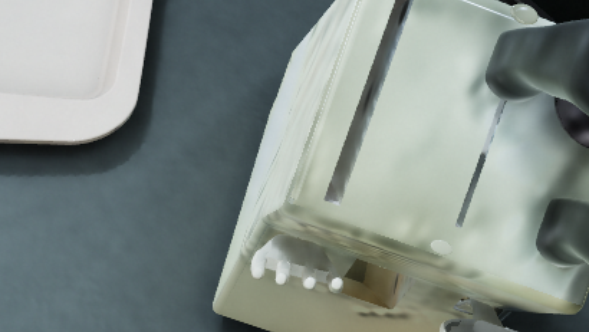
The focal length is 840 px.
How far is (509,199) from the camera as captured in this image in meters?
0.191

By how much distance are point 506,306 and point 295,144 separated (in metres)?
0.074

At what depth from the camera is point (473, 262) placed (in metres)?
0.191

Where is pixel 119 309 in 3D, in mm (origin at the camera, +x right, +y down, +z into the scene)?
(-56, 46, 273)

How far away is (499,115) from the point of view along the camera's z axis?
7.54 inches

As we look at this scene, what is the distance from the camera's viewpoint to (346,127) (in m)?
0.188

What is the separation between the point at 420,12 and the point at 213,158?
0.143 m

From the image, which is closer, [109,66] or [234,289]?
[234,289]

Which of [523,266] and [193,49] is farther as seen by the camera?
[193,49]

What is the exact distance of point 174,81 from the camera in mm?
330

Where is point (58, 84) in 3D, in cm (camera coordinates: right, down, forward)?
(-8.7, -3.0, 31.1)

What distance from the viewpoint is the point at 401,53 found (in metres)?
0.188

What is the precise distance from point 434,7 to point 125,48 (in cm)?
15.8

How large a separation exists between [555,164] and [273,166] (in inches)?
3.15

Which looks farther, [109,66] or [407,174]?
[109,66]

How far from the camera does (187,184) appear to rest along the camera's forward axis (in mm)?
306

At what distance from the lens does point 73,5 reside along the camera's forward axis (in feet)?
1.094
